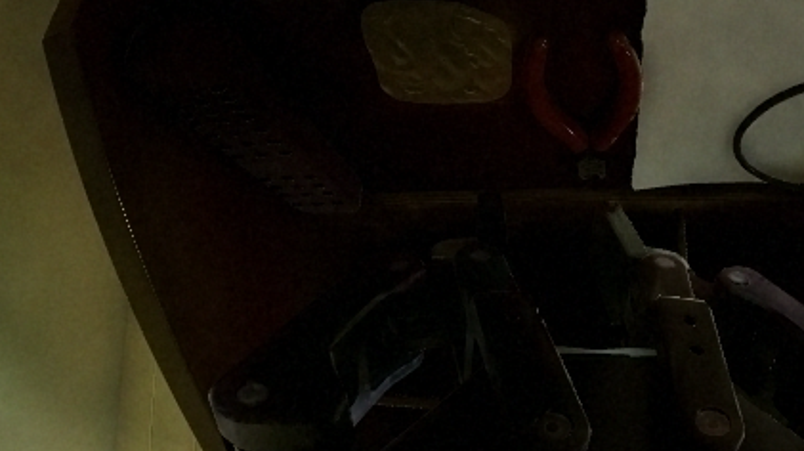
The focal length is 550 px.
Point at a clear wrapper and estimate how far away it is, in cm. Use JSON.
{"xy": [432, 33], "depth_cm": 18.5}
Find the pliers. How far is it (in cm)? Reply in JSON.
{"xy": [615, 37], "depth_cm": 17.2}
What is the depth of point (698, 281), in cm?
12.6
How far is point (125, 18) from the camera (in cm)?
17.7
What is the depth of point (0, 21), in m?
0.477
